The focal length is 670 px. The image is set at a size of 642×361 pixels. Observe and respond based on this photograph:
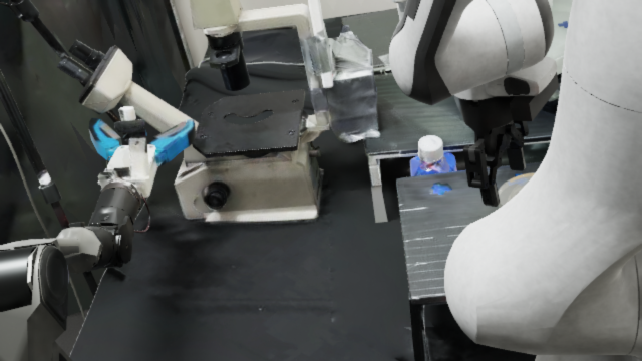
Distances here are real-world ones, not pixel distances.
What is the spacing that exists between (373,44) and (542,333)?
3.360 ft

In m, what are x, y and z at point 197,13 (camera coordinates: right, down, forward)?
(-0.194, -0.261, 1.042)

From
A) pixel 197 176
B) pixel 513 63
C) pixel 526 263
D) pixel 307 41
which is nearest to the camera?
pixel 526 263

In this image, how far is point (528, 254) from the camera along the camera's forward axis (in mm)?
453

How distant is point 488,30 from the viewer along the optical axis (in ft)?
2.312

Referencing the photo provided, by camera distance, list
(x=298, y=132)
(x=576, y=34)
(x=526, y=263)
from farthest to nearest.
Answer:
(x=298, y=132) > (x=526, y=263) > (x=576, y=34)

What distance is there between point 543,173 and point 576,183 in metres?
0.041

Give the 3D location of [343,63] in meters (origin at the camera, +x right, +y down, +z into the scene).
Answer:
(0.038, -0.199, 1.137)

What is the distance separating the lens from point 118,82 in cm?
115.1

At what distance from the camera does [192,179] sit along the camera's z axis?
1.229 meters

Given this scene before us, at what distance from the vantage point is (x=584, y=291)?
437 mm

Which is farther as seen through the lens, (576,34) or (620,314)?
(620,314)

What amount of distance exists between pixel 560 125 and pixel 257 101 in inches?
34.80

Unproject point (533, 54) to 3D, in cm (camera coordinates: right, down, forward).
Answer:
(23.1, -13.7, 72.4)

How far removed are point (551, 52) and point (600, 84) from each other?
839mm

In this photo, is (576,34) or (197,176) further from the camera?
(197,176)

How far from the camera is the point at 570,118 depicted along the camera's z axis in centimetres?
39.3

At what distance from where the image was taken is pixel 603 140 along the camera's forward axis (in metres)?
0.374

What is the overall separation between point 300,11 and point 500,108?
0.364 meters

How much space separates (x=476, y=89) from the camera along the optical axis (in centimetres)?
83.8

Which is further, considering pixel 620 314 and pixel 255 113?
pixel 255 113

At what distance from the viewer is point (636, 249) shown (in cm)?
40.7
